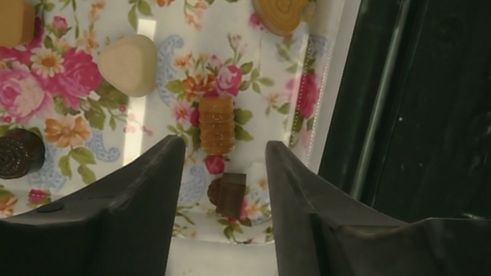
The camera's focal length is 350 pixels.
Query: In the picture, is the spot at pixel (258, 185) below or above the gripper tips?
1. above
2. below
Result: 2.
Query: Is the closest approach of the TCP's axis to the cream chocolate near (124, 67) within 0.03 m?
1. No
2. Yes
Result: 1.
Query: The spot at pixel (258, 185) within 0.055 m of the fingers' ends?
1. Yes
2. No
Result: 2.
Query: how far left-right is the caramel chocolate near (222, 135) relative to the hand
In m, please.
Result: 0.003 m to the left
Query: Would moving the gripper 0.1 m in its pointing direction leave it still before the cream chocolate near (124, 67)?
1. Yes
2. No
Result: 2.
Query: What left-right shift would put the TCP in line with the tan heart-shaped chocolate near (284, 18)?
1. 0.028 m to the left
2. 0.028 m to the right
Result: 2.
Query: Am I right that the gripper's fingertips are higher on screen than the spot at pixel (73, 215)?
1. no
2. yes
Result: 2.
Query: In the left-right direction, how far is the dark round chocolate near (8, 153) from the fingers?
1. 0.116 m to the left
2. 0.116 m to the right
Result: 1.
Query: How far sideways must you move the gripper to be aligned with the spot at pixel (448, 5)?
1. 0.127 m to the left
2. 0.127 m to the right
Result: 2.
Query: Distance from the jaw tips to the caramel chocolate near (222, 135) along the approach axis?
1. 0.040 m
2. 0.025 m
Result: 2.
